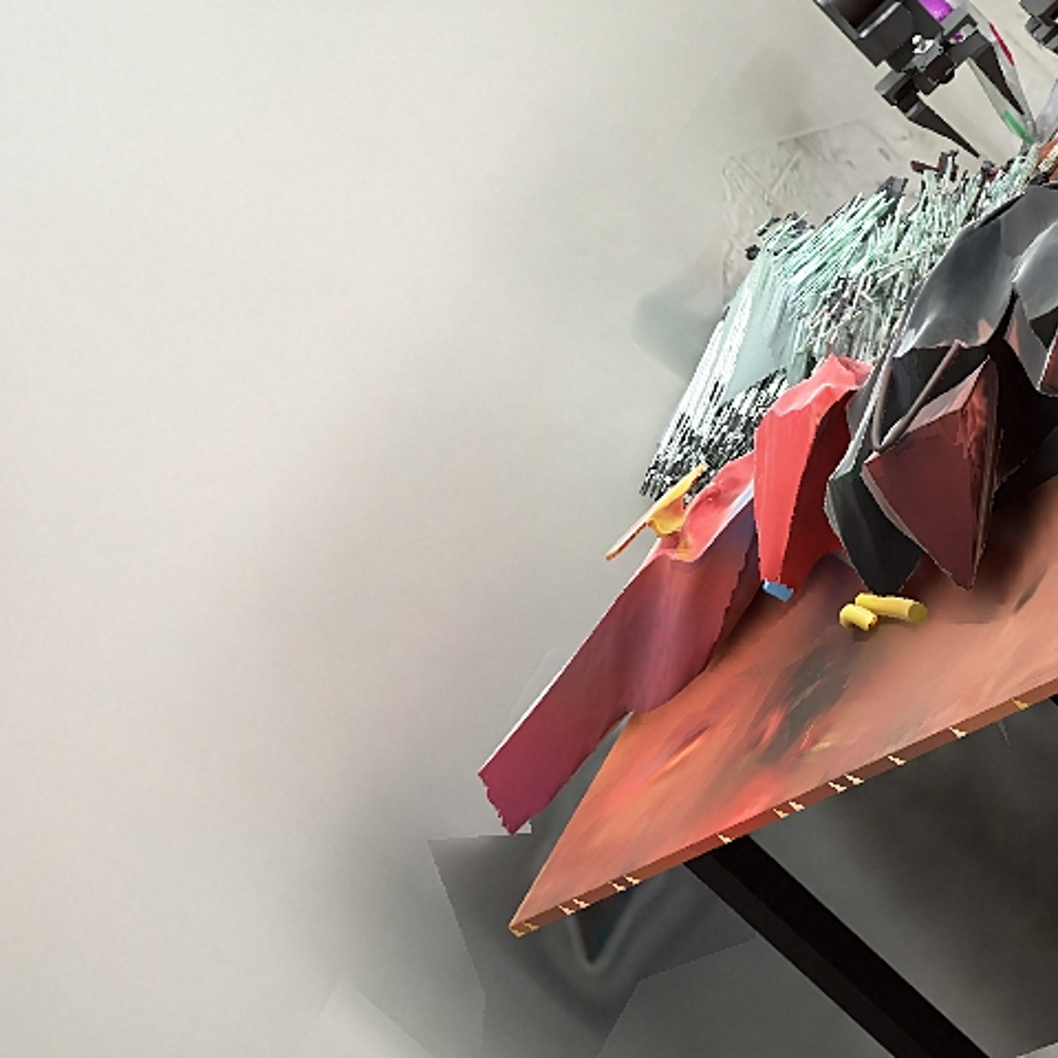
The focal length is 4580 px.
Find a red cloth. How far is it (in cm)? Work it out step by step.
Pixel: (519, 779)
Opposite edges: (602, 619), (686, 685)
Apparent span = sqrt((686 - 602)**2 + (685 - 619)**2) = 107 px
Real span ~ 8.8 cm
Depth = focal length * real span / apparent span = 4580 * 8.8 / 107 = 376.7 cm
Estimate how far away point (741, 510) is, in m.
3.666
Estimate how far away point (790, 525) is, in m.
3.562
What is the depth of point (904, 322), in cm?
354.4
